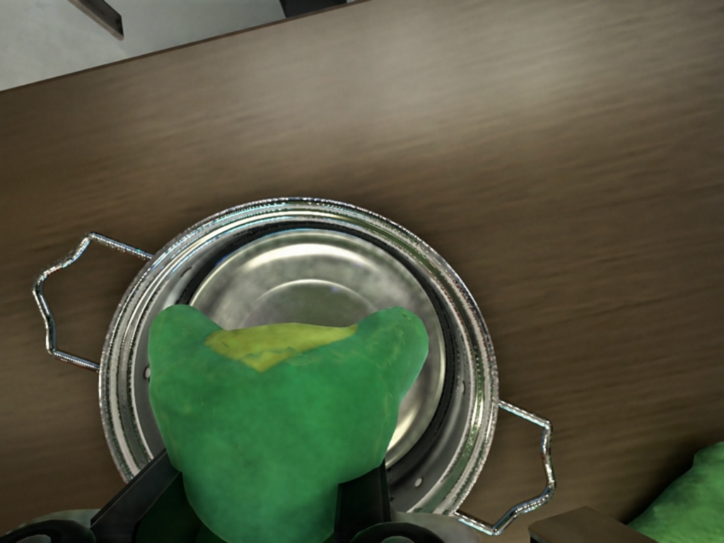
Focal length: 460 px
- What depth does the camera see the green doll near (x=261, y=474) at in m? Just the number.
= 0.066
- What depth does the camera see the point at (x=196, y=500) at in m? Just the number.
= 0.070
- What depth does the camera see the point at (x=53, y=63) at in m? Just the number.
= 0.815
- What depth does the camera see the point at (x=214, y=208) at in m? Just the number.
= 0.141
- What depth does the camera see the point at (x=631, y=100) at in m? Just the number.
= 0.138
